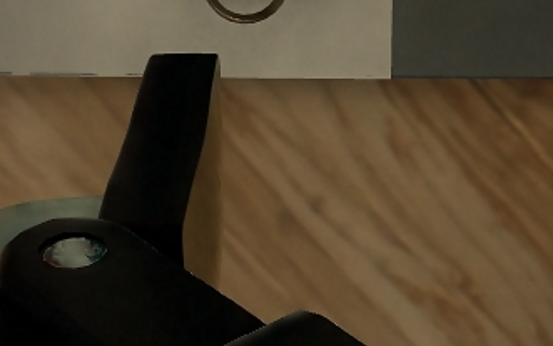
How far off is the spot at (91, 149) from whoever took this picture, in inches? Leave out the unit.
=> 8.7
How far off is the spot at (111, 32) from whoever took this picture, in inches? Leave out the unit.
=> 8.0
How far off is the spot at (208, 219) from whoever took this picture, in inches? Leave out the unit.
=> 5.4
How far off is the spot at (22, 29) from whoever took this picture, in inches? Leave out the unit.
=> 8.1
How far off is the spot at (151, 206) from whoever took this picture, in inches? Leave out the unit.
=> 5.0
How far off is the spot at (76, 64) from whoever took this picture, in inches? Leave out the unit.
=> 8.1
